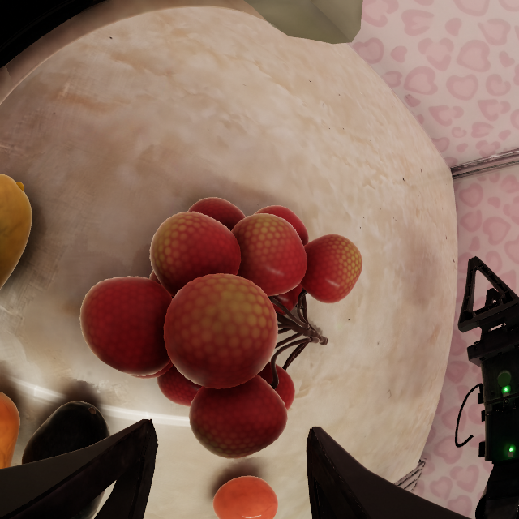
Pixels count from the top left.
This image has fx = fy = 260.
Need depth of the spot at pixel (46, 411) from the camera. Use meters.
0.098

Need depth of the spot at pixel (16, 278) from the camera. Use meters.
0.100

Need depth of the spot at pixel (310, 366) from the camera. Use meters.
0.204

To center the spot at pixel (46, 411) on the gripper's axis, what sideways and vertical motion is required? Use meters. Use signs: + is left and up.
[0.114, -0.026]

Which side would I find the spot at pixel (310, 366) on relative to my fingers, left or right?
right

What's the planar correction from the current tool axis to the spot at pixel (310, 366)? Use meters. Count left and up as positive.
[-0.054, -0.040]

